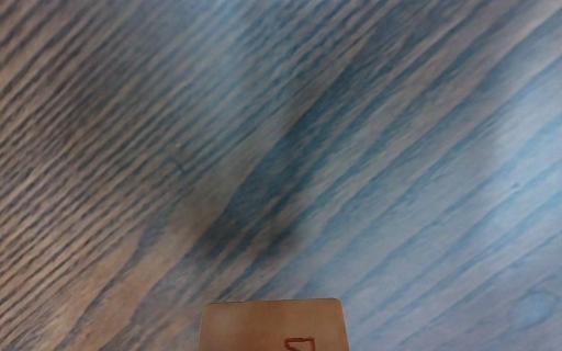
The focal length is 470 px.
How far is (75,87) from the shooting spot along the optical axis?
0.402 feet

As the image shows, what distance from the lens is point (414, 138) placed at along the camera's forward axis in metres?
0.122

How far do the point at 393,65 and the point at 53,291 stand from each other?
12.2 centimetres

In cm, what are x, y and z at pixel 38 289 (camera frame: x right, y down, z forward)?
(-7.6, 3.6, 14.8)

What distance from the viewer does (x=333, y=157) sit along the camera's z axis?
12.6cm

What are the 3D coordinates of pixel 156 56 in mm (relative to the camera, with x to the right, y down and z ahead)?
(-31, -30, 118)

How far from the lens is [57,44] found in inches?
4.67

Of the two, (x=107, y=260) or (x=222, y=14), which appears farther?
(x=107, y=260)

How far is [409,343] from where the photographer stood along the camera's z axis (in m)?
0.148

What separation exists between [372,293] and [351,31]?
76 millimetres

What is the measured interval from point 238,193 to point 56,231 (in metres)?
0.056

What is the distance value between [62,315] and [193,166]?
70 millimetres

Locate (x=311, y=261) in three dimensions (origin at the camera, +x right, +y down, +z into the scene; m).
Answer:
(0.009, 0.025, 0.138)

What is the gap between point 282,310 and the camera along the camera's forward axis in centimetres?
9.7

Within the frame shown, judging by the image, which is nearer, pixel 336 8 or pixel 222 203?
pixel 336 8

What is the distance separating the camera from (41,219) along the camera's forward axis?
13.9 cm

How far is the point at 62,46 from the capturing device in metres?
0.119

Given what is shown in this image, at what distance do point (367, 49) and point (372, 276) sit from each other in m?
0.065

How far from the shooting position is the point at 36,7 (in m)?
0.115

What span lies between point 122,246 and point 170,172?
2.9 centimetres

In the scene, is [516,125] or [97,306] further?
[97,306]
